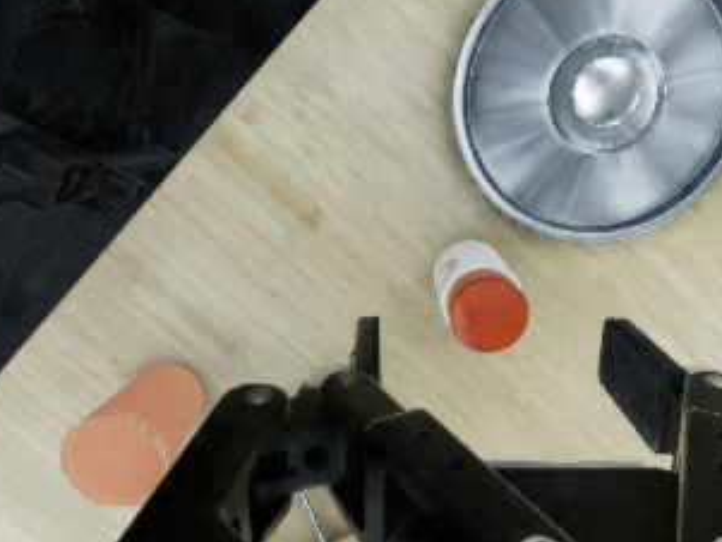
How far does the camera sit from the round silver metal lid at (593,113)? 19.3 centimeters
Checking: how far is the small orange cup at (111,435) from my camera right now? 23.7 centimeters
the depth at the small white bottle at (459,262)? 20.0 centimeters
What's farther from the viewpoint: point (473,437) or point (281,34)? point (281,34)
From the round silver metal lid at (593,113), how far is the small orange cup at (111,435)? 24.1 centimeters
